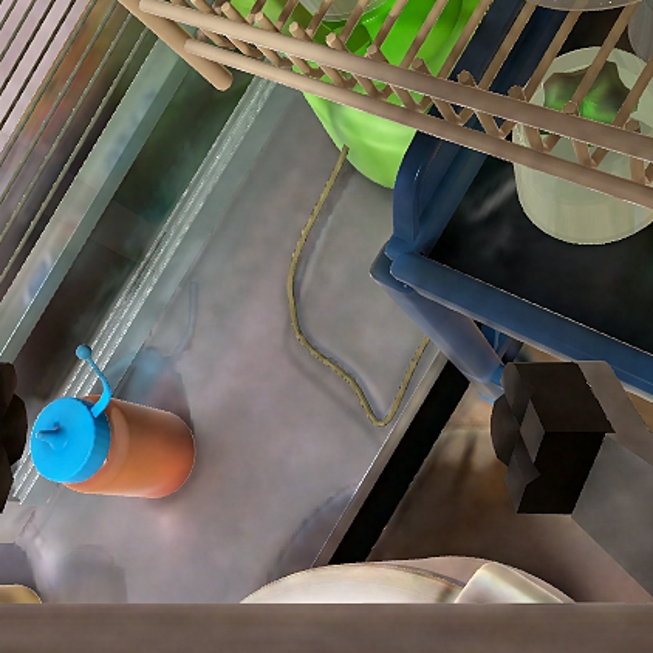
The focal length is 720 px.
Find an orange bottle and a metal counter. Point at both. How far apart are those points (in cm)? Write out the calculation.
Orange bottle: pixel (144, 440), depth ≈ 53.2 cm
Metal counter: pixel (248, 149), depth ≈ 62.8 cm
Gap across the image ≈ 24.9 cm
Depth gap = 62.8 - 53.2 = 9.6 cm
Straight-line distance = √(gap across the image² + depth gap²) = √(24.9² + 9.6²) = 26.7 cm
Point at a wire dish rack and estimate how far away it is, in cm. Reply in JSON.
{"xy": [602, 135], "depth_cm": 16.3}
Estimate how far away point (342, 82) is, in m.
0.242
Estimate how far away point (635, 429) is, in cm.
9.8
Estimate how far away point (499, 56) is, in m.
0.226
